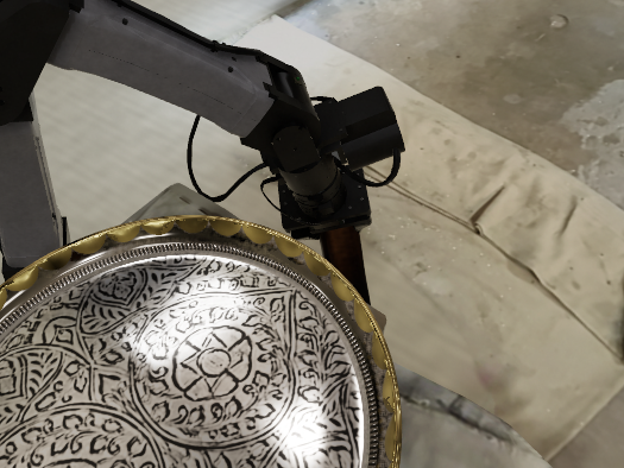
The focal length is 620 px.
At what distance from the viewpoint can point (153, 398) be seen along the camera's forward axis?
380mm

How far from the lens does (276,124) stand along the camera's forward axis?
1.776 ft

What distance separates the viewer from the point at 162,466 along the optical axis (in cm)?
35.2

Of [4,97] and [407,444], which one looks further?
[4,97]

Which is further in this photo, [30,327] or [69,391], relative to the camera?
[30,327]

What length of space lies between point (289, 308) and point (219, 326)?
4.8 cm

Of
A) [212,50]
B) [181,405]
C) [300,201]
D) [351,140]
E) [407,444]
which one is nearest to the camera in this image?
[407,444]

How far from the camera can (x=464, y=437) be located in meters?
0.349

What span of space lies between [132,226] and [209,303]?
8.8 centimetres

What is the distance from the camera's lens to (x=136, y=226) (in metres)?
0.453

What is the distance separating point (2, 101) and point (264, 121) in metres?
0.207

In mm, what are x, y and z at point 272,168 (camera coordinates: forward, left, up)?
(614, 39, 66)

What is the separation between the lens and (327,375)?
376mm

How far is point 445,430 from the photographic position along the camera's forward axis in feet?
1.150

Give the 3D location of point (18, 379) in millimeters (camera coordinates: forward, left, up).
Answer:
(403, 196, -97)

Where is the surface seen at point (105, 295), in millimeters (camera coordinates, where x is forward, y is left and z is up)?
(440, 149, -44)

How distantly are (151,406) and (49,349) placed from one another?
3.66 inches

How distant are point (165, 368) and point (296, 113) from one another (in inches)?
9.98

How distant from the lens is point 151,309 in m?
0.426

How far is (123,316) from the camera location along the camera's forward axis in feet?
1.393

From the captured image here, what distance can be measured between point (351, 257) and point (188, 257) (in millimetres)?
328

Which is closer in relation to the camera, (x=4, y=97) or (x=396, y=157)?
(x=4, y=97)

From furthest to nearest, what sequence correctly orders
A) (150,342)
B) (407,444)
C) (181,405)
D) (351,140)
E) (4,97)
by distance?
(351,140), (4,97), (150,342), (181,405), (407,444)
